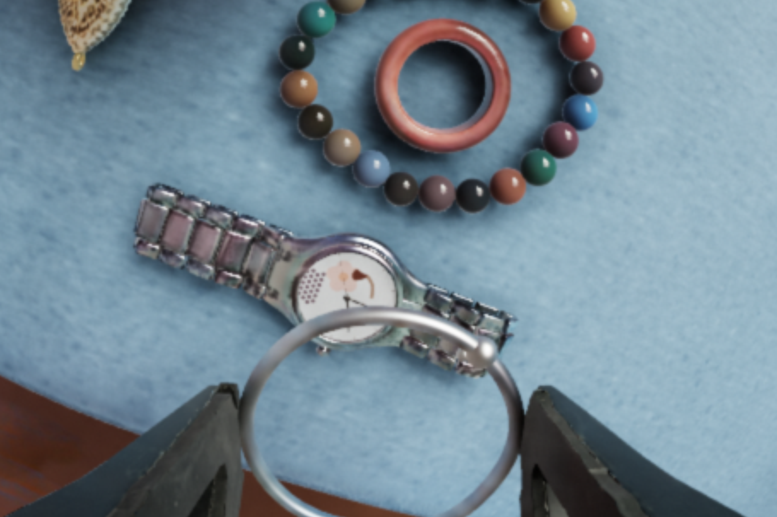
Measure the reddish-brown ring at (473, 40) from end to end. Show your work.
True span ~ 2.9 cm
Endpoints: (373, 86), (512, 86)
Apparent span = 512 - 373 = 139 px
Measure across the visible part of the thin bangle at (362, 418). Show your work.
True span ~ 4.9 cm
Endpoints: (240, 398), (520, 445)
Apparent span = sqrt((520 - 240)**2 + (445 - 398)**2) = 284 px
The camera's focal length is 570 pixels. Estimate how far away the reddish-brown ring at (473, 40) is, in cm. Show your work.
Depth = focal length * true span / apparent span = 570 * 2.9 / 139 = 11.9 cm
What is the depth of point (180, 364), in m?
0.148
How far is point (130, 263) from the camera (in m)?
0.137
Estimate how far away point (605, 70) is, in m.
0.119
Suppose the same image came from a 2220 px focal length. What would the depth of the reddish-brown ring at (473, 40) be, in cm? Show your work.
Depth = focal length * true span / apparent span = 2220 * 2.9 / 139 = 46.3 cm
